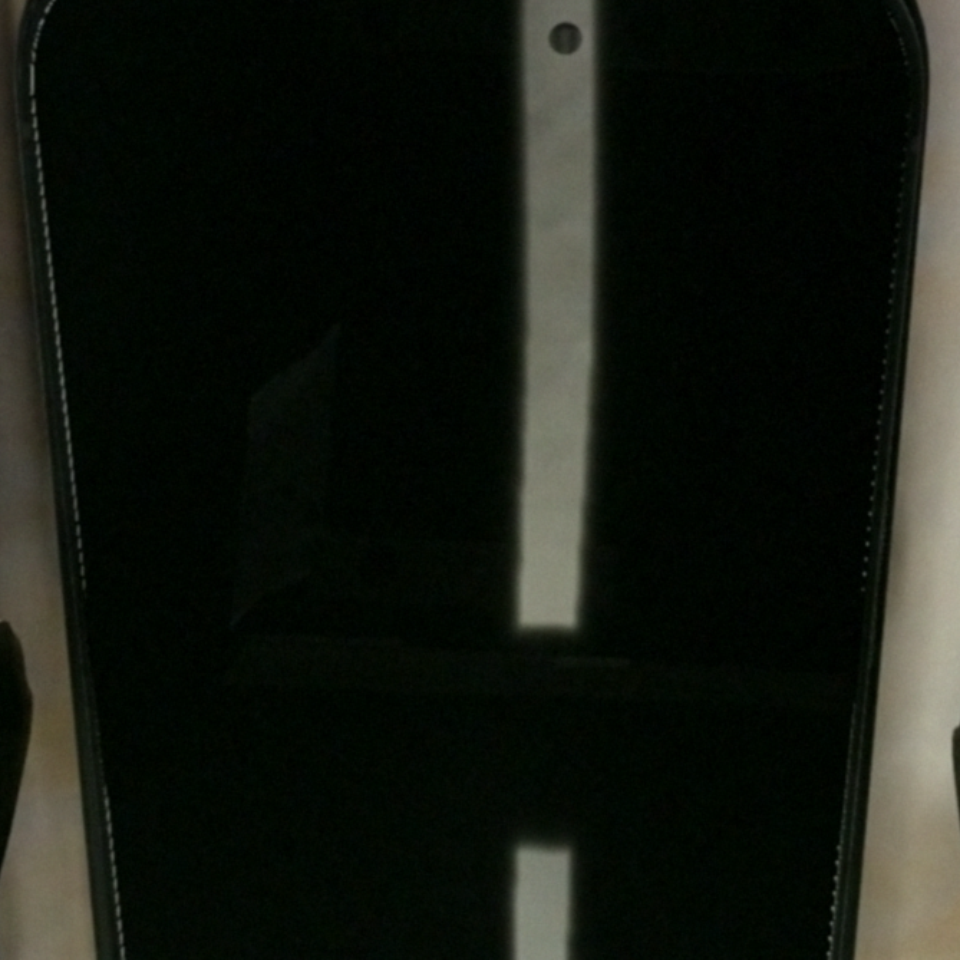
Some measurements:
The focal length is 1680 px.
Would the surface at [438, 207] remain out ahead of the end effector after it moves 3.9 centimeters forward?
No.
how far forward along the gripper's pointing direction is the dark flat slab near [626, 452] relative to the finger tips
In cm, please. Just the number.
1.0
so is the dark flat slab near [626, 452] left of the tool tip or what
No.
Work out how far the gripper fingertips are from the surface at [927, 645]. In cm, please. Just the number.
5.3
